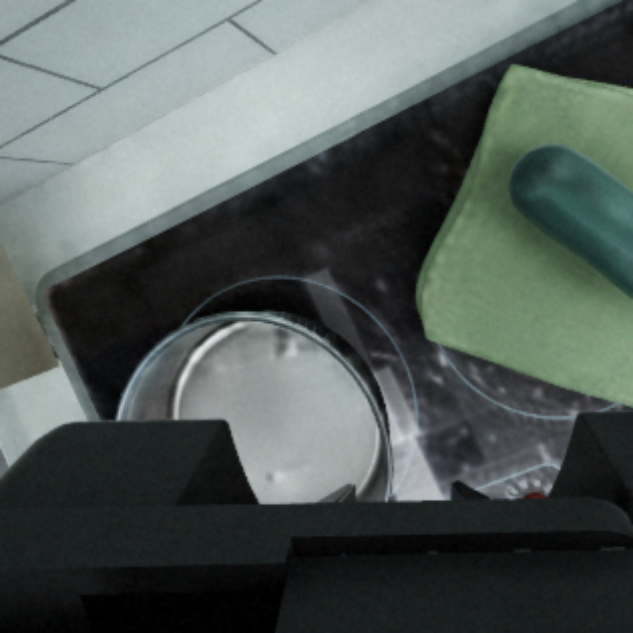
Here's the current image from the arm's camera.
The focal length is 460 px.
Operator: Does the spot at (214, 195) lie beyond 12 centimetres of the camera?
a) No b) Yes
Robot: b)
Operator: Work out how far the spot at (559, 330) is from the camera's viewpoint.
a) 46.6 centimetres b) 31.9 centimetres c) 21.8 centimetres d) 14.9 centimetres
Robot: d)
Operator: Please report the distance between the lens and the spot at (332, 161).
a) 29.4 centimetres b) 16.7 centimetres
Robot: b)
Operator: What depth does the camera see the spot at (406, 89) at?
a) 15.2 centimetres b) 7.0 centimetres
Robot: a)
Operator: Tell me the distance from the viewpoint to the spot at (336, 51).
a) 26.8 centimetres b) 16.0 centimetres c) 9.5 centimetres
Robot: b)
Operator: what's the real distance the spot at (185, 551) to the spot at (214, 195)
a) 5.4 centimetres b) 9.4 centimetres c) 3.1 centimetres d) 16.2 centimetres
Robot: d)
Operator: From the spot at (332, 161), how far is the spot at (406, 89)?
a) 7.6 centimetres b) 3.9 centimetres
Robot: b)
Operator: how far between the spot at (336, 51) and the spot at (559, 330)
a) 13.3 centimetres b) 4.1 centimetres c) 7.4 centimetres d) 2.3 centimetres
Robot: a)
